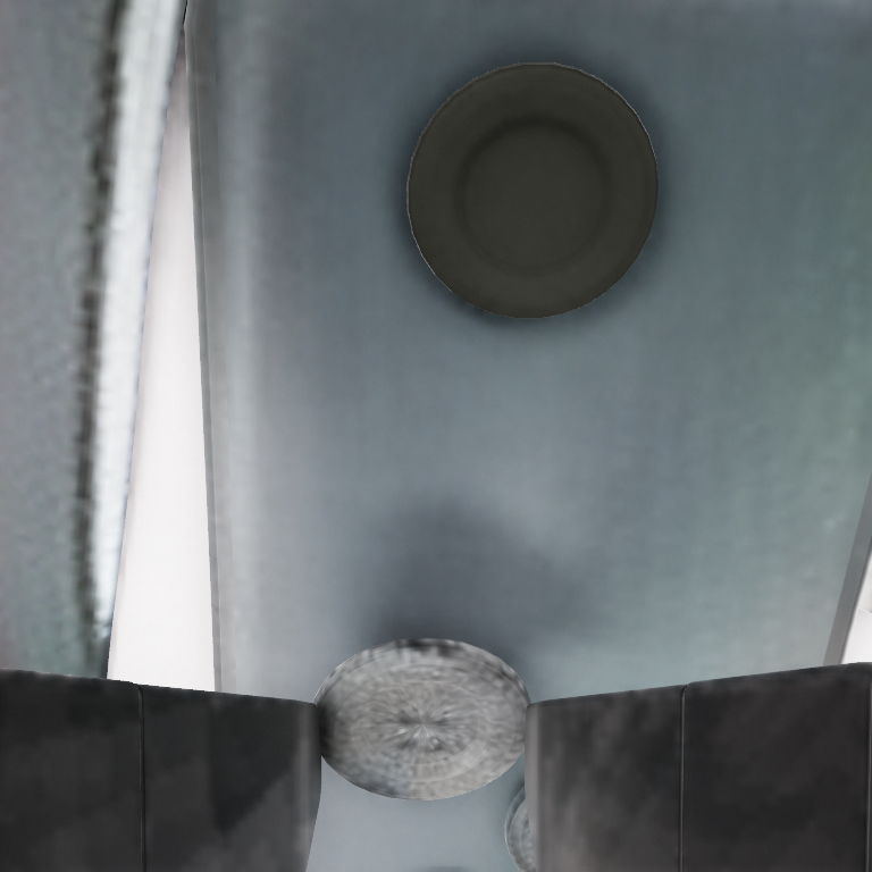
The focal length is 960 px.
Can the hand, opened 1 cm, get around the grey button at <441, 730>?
nope
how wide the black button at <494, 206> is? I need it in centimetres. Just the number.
2.5
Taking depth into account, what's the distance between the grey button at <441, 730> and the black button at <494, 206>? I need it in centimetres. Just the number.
5.8
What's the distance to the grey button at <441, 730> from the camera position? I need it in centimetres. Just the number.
10.9
